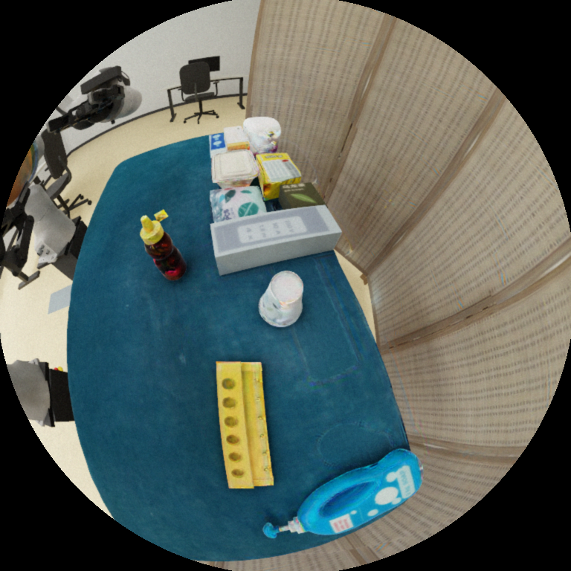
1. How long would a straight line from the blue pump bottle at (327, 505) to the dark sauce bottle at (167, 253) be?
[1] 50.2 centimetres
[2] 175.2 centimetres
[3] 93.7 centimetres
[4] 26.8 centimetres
1
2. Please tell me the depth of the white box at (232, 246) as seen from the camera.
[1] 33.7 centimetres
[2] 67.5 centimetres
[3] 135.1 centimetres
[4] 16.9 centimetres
1
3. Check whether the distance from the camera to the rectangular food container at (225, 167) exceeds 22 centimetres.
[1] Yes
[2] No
1
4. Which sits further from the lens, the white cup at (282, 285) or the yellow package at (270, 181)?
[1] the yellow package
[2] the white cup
1
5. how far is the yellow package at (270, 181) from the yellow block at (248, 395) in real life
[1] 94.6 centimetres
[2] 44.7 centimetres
2
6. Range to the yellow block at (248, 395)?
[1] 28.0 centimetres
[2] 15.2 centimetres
1
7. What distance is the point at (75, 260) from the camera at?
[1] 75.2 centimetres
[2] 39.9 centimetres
2
